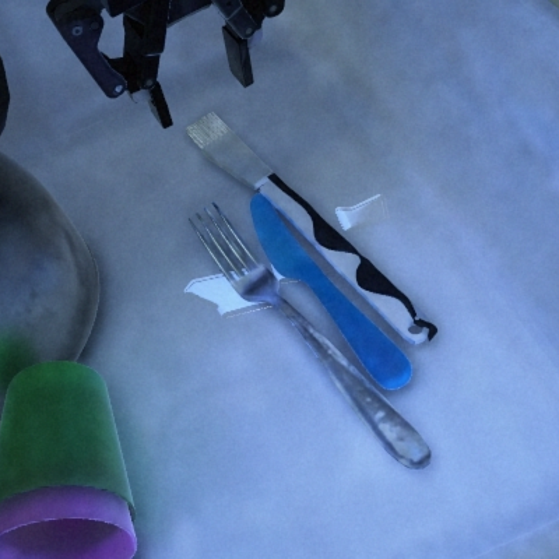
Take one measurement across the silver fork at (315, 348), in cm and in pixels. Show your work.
Actual size ≈ 21.1 cm
Opposite edges: (195, 213), (422, 469)
Size in the image = √((422 - 195)² + (469 - 213)²) = 342 px
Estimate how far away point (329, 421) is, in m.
0.385
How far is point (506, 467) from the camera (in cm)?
35.0
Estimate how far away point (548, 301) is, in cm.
36.6
